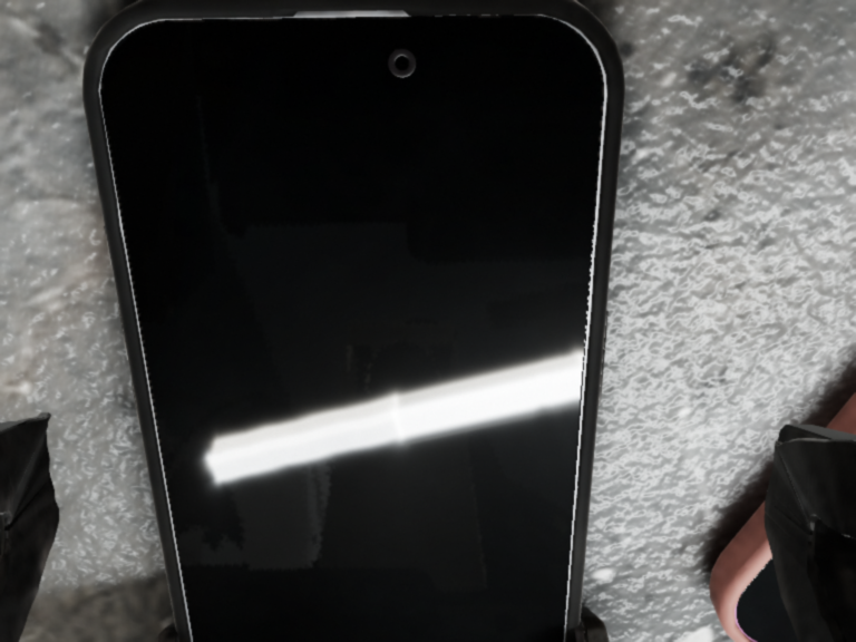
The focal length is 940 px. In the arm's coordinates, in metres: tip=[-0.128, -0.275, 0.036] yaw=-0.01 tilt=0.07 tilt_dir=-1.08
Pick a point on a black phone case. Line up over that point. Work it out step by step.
Black phone case: at (94, 59)
Spot straight below the gripper: (407, 360)
Gap right in the image ≈ -0.041 m
Gap up in the image ≈ 0.048 m
Image right, in the arm's axes = (cos(yaw), sin(yaw)) = (cos(-0.01), sin(-0.01)) = (1.000, -0.010)
Image up, in the arm's axes = (-sin(yaw), cos(yaw)) = (0.010, 1.000)
Move = gap right × image right + gap up × image up = -0.041 × (1.000, -0.010) + 0.048 × (0.010, 1.000) = (-0.041, 0.048) m
Target = tip + move = (-0.128, -0.275) + (-0.041, 0.048) = (-0.169, -0.227) m
Distance to move = √((-0.041)² + 0.048²) = 0.063 m
Already lined up (within 0.02 m)? 0.063 ≥ 0.02, so no
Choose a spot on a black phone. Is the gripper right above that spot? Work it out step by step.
Black phone: at (275, 288)
Spot straight below the gripper: (407, 360)
Gap right in the image ≈ -0.019 m
Gap up in the image ≈ 0.013 m
Image right, in the arm's axes = (cos(yaw), sin(yaw)) = (cos(-0.01), sin(-0.01)) = (1.000, -0.010)
Image up, in the arm's axes = (-sin(yaw), cos(yaw)) = (0.010, 1.000)
Move = gap right × image right + gap up × image up = -0.019 × (1.000, -0.010) + 0.013 × (0.010, 1.000) = (-0.019, 0.013) m
Target = tip + move = (-0.128, -0.275) + (-0.019, 0.013) = (-0.147, -0.262) m
Distance to move = √((-0.019)² + 0.013²) = 0.023 m
Lined up (within 0.02 m)? 0.023 ≥ 0.02, so no
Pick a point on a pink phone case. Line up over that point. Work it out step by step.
Pink phone case: at (730, 583)
Spot straight below the gripper: (407, 360)
Gap right in the image ≈ 0.058 m
Gap up in the image ≈ -0.047 m
Image right, in the arm's axes = (cos(yaw), sin(yaw)) = (cos(-0.01), sin(-0.01)) = (1.000, -0.010)
Image up, in the arm's axes = (-sin(yaw), cos(yaw)) = (0.010, 1.000)
Move = gap right × image right + gap up × image up = 0.058 × (1.000, -0.010) + (-0.047) × (0.010, 1.000) = (0.058, -0.048) m
Target = tip + move = (-0.128, -0.275) + (0.058, -0.048) = (-0.070, -0.323) m
Distance to move = √(0.058² + (-0.048)²) = 0.075 m
Already lined up (within 0.02 m)? 0.075 ≥ 0.02, so no
